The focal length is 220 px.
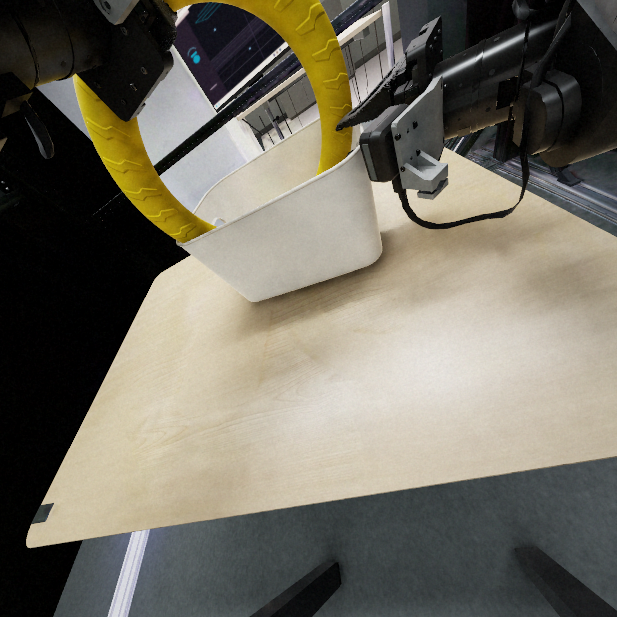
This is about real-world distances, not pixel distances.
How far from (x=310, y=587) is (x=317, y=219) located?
730mm

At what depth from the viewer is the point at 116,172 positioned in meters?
0.213

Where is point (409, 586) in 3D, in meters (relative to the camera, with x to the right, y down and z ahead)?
(0.239, 0.659, 0.523)

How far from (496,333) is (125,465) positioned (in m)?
0.486

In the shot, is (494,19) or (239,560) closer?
(239,560)

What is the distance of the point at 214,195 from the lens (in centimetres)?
38.0

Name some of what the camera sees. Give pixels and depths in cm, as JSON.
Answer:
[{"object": "white plastic basket", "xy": [280, 236], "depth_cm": 25.7}]

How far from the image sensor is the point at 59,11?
0.347 ft

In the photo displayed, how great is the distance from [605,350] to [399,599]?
74.7cm

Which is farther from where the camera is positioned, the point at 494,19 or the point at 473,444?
the point at 494,19

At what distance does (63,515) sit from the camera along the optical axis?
0.313 meters

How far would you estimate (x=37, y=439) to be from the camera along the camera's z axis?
0.942m

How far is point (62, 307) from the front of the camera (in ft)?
3.567

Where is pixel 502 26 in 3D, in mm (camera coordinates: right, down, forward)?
(902, -1314, 1006)

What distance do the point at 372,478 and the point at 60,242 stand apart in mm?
1792

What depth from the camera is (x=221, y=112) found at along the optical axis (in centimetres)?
87.8

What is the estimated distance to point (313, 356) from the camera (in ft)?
0.881
